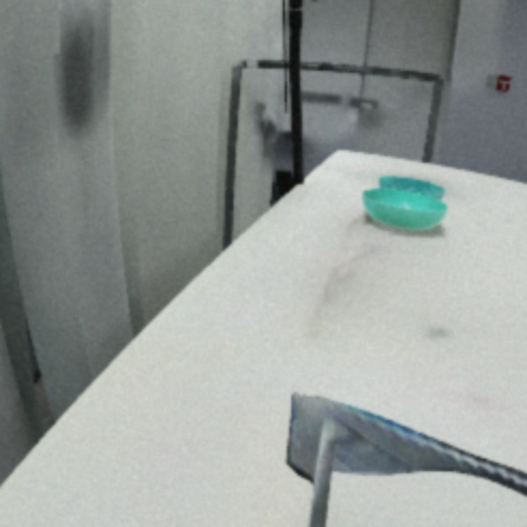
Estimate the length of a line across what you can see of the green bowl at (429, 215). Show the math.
Actual size ~ 13.9 cm
Edges: (362, 202), (445, 216)
Apparent size = sqrt((445 - 362)**2 + (216 - 202)**2) = 84 px
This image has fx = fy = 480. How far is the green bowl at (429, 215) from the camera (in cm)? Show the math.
Distance = focal length * actual size / apparent size = 480 * 13.9 / 84 = 79.4 cm
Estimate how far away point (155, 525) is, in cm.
23.1
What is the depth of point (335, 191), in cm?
96.1
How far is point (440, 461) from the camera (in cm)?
17.6
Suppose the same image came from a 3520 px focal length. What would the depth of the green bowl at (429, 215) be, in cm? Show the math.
Distance = focal length * actual size / apparent size = 3520 * 13.9 / 84 = 582.5 cm
